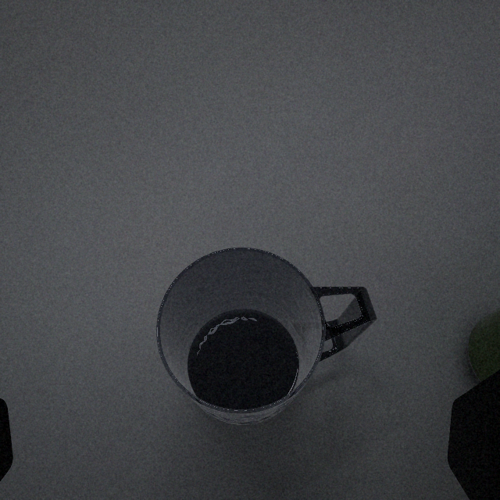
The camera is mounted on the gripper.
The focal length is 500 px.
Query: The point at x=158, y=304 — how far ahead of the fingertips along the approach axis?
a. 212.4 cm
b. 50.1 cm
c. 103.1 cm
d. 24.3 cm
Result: d
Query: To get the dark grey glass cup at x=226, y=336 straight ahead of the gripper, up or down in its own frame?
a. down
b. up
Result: a
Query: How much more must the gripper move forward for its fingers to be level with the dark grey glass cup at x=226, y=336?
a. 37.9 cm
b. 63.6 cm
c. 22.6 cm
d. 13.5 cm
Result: c
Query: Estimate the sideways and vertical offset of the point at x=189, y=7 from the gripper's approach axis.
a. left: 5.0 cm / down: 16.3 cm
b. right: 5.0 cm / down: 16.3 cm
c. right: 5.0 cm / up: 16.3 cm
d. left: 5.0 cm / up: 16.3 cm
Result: d
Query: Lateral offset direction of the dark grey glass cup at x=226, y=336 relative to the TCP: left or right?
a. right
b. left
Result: b
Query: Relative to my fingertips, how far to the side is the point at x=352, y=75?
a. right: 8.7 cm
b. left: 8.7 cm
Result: a
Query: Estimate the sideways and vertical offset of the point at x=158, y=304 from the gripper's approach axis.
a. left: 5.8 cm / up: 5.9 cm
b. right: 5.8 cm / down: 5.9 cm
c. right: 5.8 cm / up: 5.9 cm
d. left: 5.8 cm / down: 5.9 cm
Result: d
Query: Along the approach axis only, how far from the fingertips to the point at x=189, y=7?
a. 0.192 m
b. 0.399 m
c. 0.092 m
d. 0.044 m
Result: b
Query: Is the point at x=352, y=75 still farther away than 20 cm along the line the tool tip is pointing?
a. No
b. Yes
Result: b
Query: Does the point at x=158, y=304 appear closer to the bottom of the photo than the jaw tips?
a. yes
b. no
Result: b
